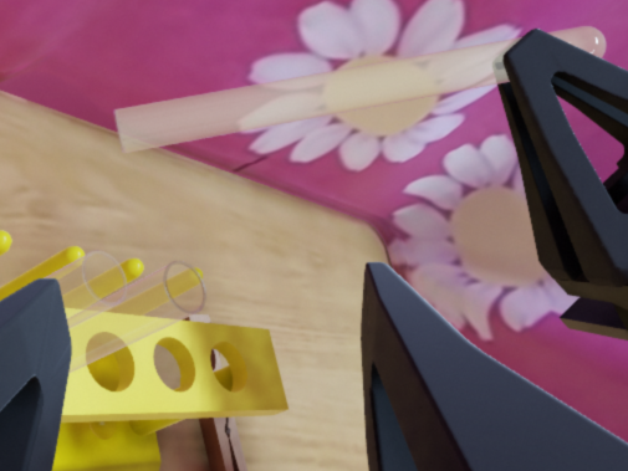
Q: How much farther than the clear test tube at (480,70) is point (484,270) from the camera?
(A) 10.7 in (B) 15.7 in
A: (B) 15.7 in
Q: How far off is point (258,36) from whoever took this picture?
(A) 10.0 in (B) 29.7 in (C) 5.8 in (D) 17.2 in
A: (D) 17.2 in
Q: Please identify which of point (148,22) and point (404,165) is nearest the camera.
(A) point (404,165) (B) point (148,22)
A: (B) point (148,22)
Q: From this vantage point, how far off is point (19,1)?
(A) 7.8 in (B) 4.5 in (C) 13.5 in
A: (C) 13.5 in
